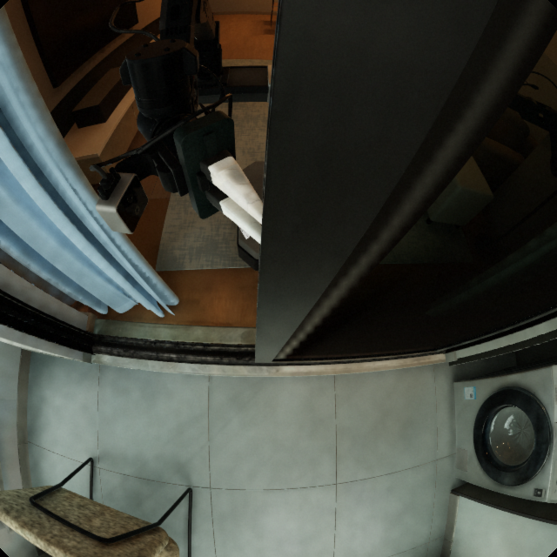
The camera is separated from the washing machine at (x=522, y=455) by 60.0 centimetres.
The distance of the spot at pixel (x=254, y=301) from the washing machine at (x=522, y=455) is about 150.4 centimetres.
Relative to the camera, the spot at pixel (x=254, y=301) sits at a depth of 133.7 centimetres.
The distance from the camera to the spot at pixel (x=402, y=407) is 118.6 centimetres.
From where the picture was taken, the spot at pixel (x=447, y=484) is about 100.0 centimetres away.
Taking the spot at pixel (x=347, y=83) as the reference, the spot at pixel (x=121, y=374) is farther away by 105.0 centimetres.
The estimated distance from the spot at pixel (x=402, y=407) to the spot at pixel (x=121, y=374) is 146.1 centimetres.
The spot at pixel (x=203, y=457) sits 102.4 centimetres from the camera.
